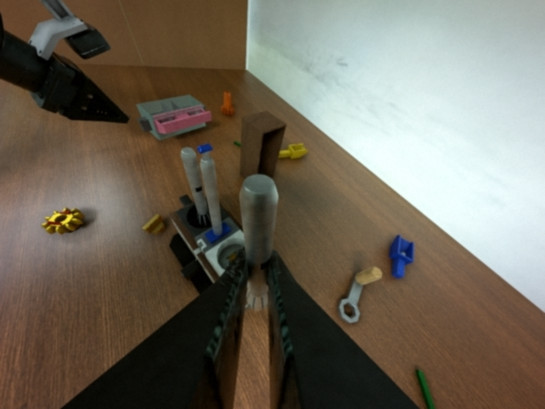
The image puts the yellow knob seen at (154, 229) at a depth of 250 mm.
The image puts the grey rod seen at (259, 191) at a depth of 45 mm.
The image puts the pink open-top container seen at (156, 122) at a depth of 353 mm.
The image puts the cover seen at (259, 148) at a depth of 278 mm.
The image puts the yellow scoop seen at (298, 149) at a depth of 454 mm.
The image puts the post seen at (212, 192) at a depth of 138 mm.
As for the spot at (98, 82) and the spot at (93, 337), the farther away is the spot at (98, 82).
